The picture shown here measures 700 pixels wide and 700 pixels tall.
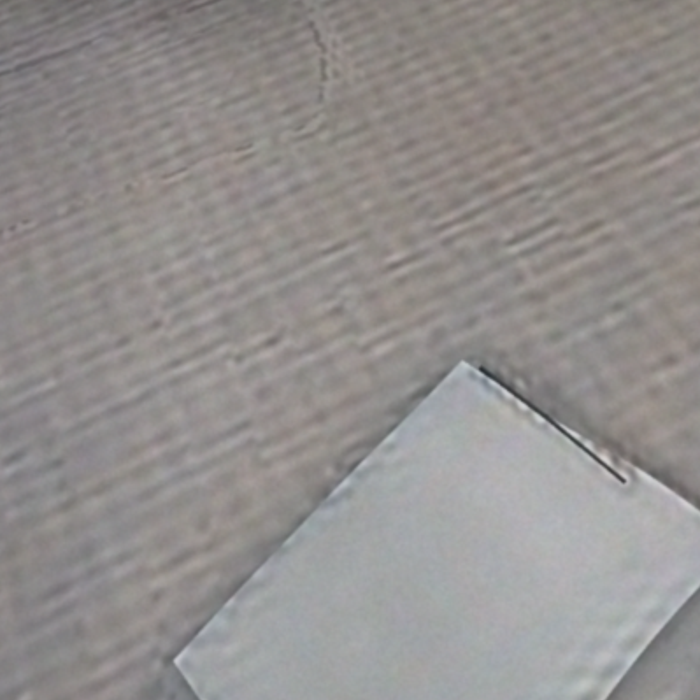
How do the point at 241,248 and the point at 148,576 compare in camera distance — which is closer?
the point at 148,576

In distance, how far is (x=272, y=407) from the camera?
0.192 m

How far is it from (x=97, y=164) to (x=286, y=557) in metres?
0.177

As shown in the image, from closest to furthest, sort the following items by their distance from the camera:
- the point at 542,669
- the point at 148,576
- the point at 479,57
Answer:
the point at 542,669 < the point at 148,576 < the point at 479,57

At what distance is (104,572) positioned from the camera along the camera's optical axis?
0.176 m

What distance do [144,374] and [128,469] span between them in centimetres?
3.3

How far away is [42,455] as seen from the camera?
19.8 centimetres

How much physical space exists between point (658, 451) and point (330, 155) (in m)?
0.159

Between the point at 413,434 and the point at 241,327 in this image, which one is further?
the point at 241,327

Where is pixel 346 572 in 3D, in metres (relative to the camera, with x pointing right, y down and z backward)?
(-0.001, 0.063, -0.157)

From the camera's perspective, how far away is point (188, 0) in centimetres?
29.0

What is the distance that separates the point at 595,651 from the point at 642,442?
0.062 m

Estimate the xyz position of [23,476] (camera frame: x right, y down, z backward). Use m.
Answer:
(-0.104, 0.042, -0.196)

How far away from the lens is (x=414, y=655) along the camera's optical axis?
144mm

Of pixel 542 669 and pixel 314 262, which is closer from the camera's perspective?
pixel 542 669

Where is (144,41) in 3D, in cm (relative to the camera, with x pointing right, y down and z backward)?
(-8.5, -12.8, -28.2)

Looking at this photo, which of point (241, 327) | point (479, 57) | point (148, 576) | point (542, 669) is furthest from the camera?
point (479, 57)

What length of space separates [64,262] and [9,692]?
5.71 inches

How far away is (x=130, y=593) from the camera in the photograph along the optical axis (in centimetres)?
17.2

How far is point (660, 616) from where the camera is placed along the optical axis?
5.45 inches

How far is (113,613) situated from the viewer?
17.0 cm

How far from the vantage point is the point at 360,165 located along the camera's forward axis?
0.232 m

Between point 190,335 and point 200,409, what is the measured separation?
2.8 centimetres
